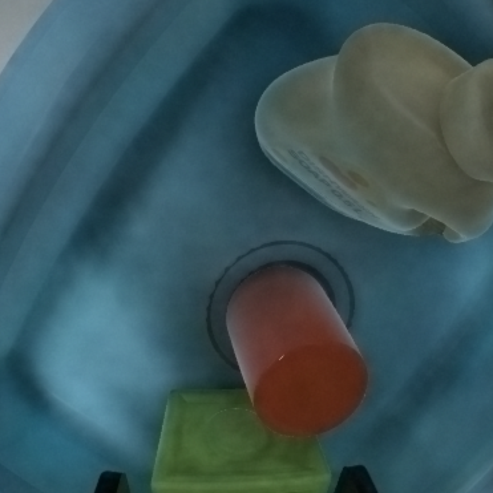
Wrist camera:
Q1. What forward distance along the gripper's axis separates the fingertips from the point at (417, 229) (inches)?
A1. 0.3

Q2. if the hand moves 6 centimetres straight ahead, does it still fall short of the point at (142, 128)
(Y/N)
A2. N

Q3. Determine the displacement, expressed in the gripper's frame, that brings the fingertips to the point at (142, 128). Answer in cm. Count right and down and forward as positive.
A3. (-3.0, -11.0, 3.3)

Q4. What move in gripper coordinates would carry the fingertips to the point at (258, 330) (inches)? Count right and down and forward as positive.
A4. (0.2, -2.1, 0.3)

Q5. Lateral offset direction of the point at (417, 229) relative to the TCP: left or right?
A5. right

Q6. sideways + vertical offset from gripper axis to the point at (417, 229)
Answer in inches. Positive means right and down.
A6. (2.0, -3.2)

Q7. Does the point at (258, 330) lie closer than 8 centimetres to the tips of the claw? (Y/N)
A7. Y

